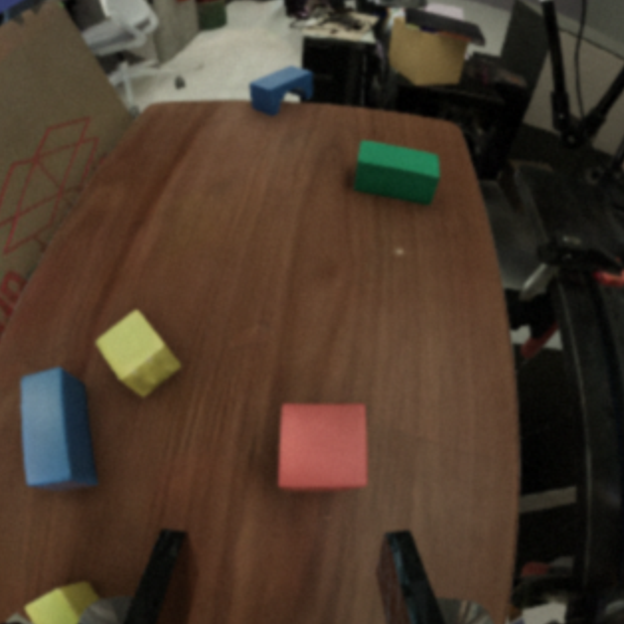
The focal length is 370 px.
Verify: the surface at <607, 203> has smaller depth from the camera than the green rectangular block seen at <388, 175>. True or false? false
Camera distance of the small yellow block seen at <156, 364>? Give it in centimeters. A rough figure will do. approximately 17 centimeters
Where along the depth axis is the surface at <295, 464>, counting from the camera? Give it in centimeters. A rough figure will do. approximately 11 centimeters
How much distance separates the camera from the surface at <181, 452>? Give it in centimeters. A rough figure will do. approximately 17 centimeters
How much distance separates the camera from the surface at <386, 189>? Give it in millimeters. approximately 254 millimeters
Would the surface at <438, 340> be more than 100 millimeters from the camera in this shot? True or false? true
